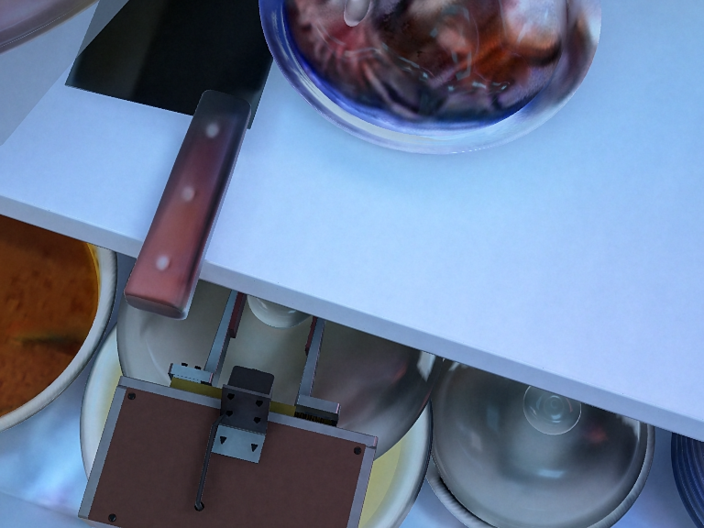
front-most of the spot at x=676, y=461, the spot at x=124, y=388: the spot at x=124, y=388
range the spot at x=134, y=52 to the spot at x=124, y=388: 18.9 centimeters
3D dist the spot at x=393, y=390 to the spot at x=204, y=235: 18.3 centimeters
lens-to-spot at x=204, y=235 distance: 66.8 centimeters
